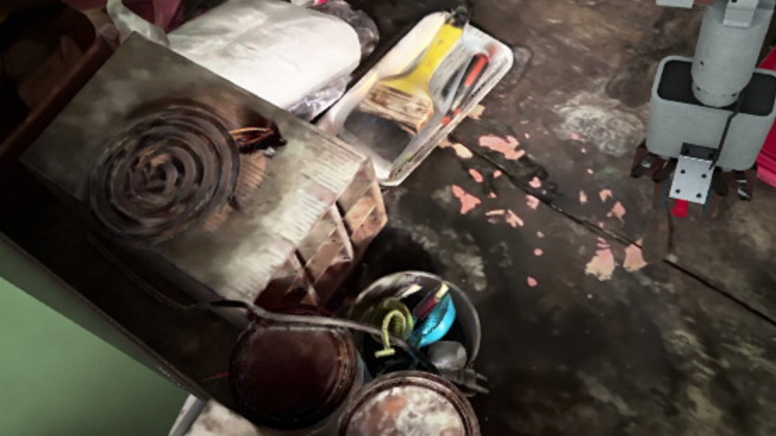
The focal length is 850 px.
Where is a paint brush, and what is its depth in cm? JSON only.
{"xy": [392, 104], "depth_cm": 93.2}
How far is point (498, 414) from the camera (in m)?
0.785
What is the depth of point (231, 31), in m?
0.976
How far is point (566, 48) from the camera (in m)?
0.937
